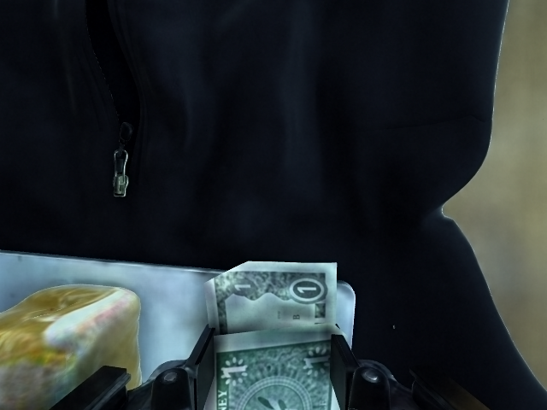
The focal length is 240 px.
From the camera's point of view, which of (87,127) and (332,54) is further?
(87,127)

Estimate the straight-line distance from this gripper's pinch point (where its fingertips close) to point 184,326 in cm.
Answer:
5.1

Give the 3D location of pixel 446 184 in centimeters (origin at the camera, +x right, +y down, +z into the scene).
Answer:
(7.1, -0.9, 9.9)

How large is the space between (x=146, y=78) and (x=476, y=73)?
157 mm

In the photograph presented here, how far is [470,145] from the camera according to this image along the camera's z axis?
95 millimetres

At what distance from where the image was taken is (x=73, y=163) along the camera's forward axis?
15.8cm

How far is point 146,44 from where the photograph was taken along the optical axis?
126 mm

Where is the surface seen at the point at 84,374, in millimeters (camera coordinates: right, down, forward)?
(-72, 65, 92)

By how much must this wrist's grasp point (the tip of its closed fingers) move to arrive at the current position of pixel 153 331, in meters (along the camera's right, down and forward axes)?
(-0.069, 0.001, 0.006)

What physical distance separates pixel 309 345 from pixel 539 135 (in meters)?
0.184

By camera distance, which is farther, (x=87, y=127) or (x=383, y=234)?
(x=87, y=127)

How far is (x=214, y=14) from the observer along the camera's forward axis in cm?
13.3

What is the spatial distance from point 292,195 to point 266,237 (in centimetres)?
3.1

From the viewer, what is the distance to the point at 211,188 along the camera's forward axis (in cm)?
14.7

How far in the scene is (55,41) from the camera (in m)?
0.146

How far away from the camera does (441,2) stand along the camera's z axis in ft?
0.337

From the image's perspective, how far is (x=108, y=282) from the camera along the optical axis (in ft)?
0.463

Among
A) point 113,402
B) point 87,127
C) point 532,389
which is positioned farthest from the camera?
point 87,127

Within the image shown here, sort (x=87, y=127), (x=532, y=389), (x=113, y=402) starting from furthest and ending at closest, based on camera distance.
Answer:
(x=87, y=127) → (x=532, y=389) → (x=113, y=402)

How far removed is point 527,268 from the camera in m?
0.148

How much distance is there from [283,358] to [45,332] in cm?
9.9

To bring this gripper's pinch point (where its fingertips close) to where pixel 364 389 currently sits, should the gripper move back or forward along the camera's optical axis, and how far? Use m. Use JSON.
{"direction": "back", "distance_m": 0.056}

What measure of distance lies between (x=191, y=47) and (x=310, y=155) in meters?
0.087

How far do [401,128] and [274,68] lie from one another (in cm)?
6.7

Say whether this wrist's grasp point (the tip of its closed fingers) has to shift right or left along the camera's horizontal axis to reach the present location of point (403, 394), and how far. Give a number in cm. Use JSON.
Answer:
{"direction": "right", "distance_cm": 4.7}

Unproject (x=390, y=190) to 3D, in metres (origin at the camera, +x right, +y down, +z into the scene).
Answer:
(0.057, -0.007, 0.117)

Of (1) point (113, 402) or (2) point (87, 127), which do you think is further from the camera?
(2) point (87, 127)
